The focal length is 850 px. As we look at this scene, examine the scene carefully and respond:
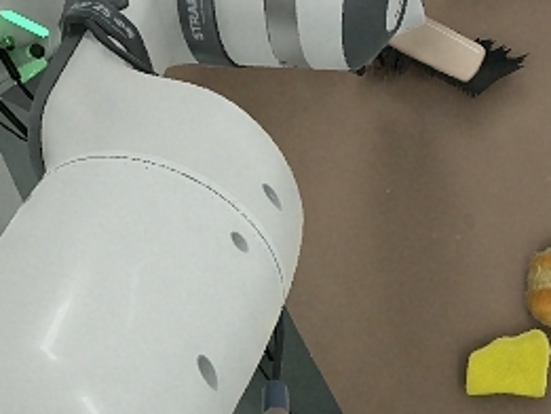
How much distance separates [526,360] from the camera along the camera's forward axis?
2.441 ft

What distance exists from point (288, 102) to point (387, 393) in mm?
314

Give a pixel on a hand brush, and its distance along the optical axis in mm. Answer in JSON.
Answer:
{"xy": [416, 43], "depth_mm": 806}

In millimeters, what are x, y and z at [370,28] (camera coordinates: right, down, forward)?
(58, -104, 511)

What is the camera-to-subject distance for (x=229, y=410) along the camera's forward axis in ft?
1.011

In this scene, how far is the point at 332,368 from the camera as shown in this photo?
0.827 metres

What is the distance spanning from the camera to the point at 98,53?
0.436 meters

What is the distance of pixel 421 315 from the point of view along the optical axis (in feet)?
2.655

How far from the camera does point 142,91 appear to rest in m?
0.371

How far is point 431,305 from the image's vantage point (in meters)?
0.808

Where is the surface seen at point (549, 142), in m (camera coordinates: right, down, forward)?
(0.264, -0.061, 0.802)

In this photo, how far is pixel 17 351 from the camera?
0.265 m
